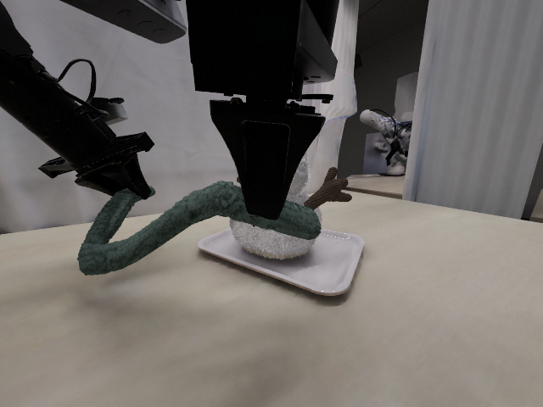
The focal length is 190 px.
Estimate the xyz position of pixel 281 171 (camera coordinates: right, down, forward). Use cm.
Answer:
(0.6, -1.9, 11.3)

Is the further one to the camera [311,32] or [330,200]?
[330,200]

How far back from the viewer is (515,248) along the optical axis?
1.080 feet

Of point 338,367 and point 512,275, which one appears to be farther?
point 512,275

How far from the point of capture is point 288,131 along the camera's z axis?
0.331 ft

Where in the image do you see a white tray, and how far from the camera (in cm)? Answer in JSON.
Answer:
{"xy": [327, 274], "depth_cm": 25.6}

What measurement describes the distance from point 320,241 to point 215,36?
1.170ft

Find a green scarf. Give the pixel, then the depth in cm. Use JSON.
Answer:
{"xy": [216, 201], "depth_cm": 13.1}

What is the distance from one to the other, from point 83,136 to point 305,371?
0.341m

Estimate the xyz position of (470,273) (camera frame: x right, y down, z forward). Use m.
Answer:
(0.279, 0.098, 0.263)

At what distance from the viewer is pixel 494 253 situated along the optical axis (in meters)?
0.316

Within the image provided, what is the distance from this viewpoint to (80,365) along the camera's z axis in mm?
153

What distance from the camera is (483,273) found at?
0.262m

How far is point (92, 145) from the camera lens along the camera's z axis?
23.6 centimetres

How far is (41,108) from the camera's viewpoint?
198 mm

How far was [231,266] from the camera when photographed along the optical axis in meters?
0.289

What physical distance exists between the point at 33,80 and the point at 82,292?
0.243 m

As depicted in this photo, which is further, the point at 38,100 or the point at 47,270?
the point at 47,270

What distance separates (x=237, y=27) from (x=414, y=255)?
1.278ft
